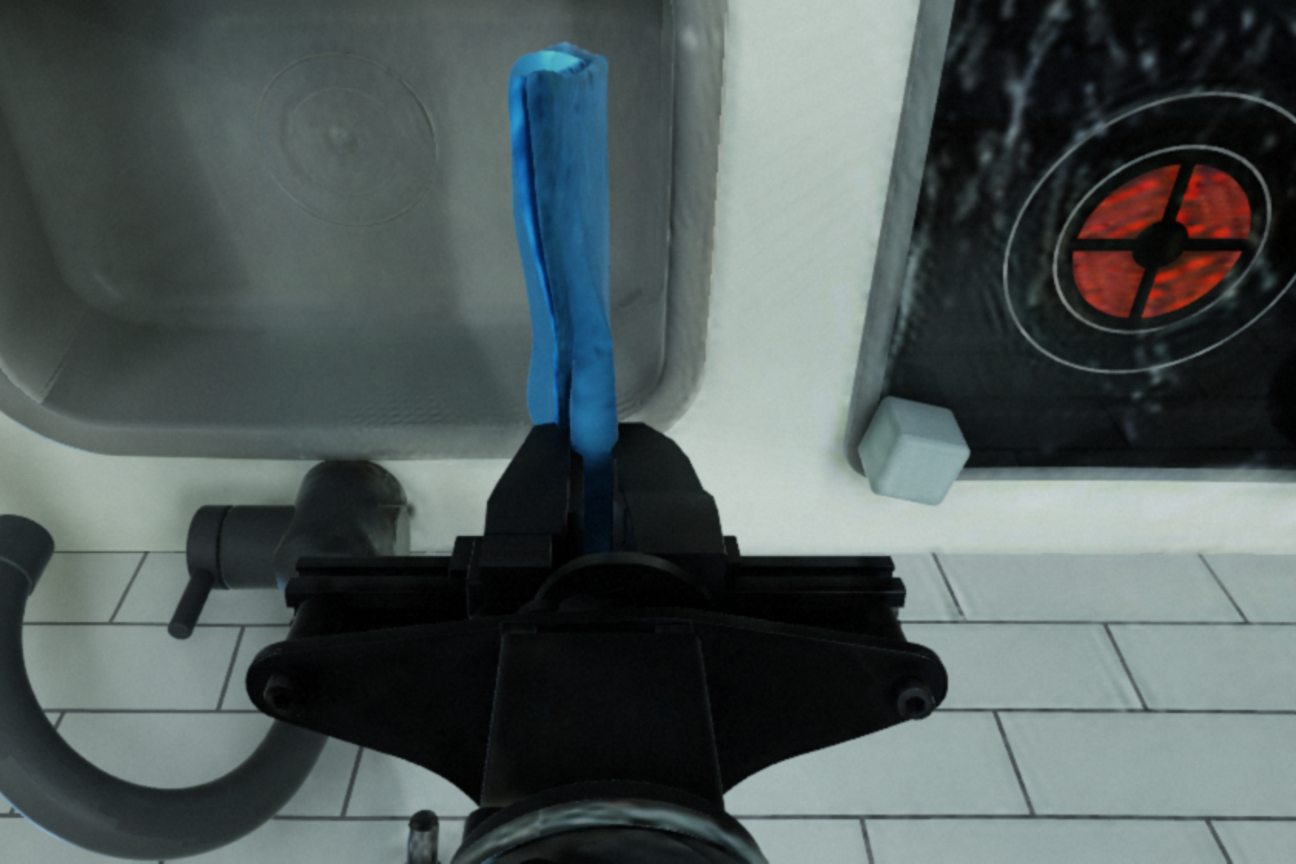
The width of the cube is 3.4 centimetres.
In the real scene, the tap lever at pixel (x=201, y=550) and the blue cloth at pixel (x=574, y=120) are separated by 21.7 centimetres, point to point.
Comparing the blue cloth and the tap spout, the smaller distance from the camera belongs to the blue cloth.
